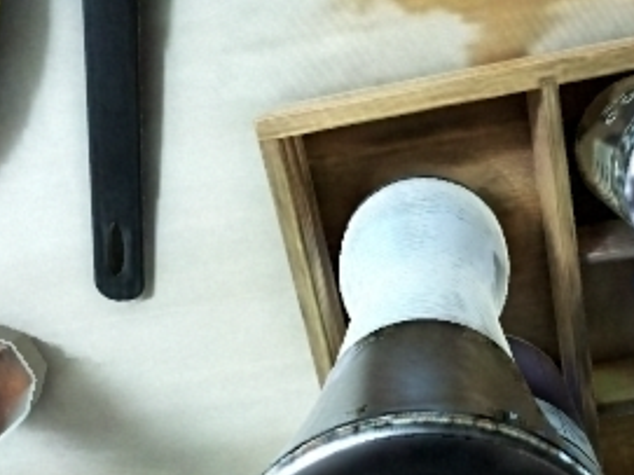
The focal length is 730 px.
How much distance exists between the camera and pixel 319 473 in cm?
9.7

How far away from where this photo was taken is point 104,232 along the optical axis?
315 mm

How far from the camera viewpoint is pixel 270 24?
0.954 feet

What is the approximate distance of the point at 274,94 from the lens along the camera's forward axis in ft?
0.976

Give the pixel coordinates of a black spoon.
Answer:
[111, 190]

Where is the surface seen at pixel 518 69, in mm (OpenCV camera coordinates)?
(65, -54, 232)

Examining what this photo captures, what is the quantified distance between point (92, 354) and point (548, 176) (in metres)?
0.213

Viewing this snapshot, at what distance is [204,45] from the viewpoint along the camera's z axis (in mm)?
296

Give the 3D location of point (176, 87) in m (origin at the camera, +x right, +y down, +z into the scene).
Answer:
(-0.053, -0.058, 0.302)

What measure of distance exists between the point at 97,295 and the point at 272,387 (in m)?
0.085

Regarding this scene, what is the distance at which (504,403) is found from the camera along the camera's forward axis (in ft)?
0.355

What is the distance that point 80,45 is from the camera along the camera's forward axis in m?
0.303

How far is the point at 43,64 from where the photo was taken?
0.307 metres

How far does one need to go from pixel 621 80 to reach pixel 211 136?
0.528ft
